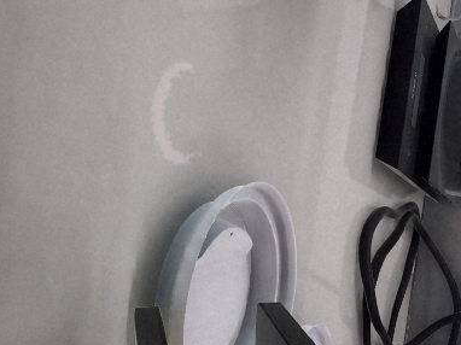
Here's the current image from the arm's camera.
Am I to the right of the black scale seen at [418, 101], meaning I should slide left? No.
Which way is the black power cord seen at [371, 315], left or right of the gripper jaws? From what I can see, right.
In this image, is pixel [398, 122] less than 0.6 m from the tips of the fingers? Yes.
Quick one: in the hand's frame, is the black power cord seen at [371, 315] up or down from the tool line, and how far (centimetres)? You'd move 9.0 cm down.
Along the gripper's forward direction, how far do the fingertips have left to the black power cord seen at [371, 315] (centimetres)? Still 21.5 cm.
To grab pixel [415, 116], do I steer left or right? Hmm, right.
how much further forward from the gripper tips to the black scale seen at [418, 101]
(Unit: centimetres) Roughly 25.3 cm.
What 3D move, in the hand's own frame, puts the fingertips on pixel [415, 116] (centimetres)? Shift 18.8 cm right, 4.6 cm up and 24.9 cm forward.
